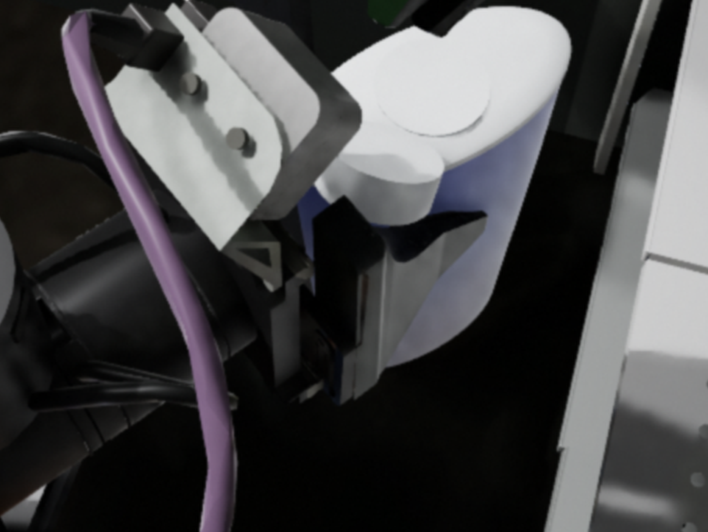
Give the depth of the spot at 393,208 relative to the camera. Answer in inches. Digits only. Answer: 15.1
Tell me by how much the spot at 456,58 is farther from the camera than the spot at 256,22. Answer in inches. Digits only. Answer: 4.0
Distance from the spot at 334,212 to the spot at 99,362? Answer in inches. Digits only. Answer: 3.1
I want the depth gap: how far behind the spot at 99,362 is the spot at 510,216? Answer in inches. Digits only. Answer: 5.3
Distance from camera to the spot at 334,212: does it exceed 9 inches? Answer: Yes.
How far is the spot at 198,198 from me, looking through this camera? Answer in inches. Digits only. Answer: 12.6
Based on this photo, what's the distance between the spot at 510,216 and the spot at 456,58? Answer in inches. Digits only. Answer: 3.7
